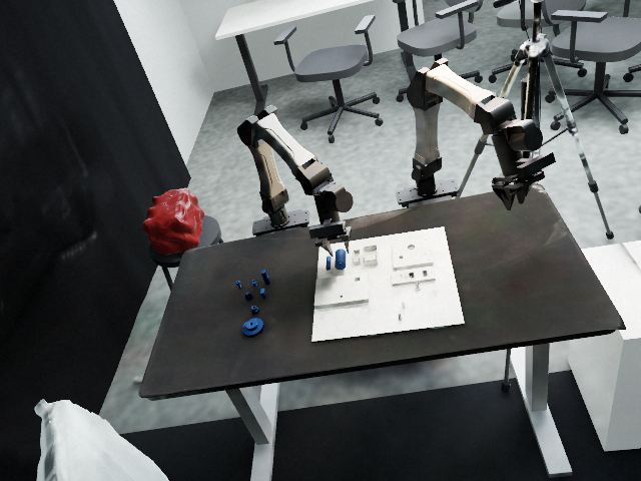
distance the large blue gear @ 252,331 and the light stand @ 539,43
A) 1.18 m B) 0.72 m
A) 1.18 m
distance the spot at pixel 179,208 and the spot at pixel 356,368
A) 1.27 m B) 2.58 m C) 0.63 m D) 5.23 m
A) 1.27 m
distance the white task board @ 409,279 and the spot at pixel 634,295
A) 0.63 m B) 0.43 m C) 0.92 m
A) 0.63 m
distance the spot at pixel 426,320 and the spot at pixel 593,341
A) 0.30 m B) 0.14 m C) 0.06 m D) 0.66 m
D) 0.66 m
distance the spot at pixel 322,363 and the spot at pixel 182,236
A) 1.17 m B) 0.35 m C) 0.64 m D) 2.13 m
A) 1.17 m
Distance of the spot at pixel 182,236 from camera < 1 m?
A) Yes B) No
B) No
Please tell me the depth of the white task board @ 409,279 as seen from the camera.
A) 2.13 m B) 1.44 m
B) 1.44 m
